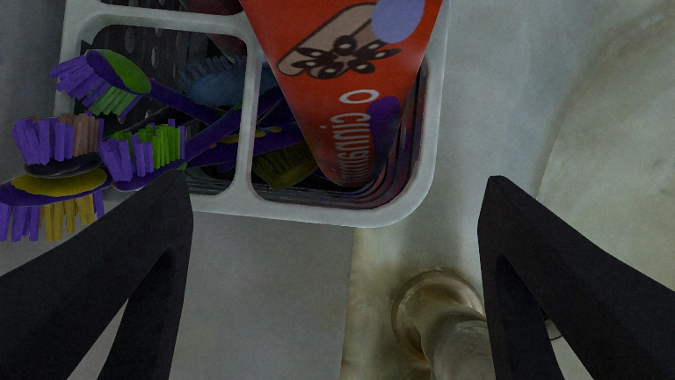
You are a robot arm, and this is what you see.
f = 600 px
Q1. Please report the distance between the lens and the toothbrush at column 106, row 78.
A: 44 centimetres
B: 18 centimetres
C: 28 centimetres
D: 11 centimetres
A1. B

Q2. Camera distance of the surface at column 308, row 101?
A: 5 centimetres
B: 34 centimetres
C: 18 centimetres
D: 10 centimetres
A2. C

Q3. camera distance: the surface at column 101, row 6 less than the surface at column 238, row 307?
A: No
B: Yes
A3. B

Q4. Tell which is farther away: the surface at column 9, row 16 or the surface at column 478, row 75.
A: the surface at column 9, row 16
B: the surface at column 478, row 75
A4. B

Q5. Calculate the distance from the toothbrush at column 106, row 78 to the surface at column 478, row 75.
A: 44 centimetres
B: 23 centimetres
A5. B

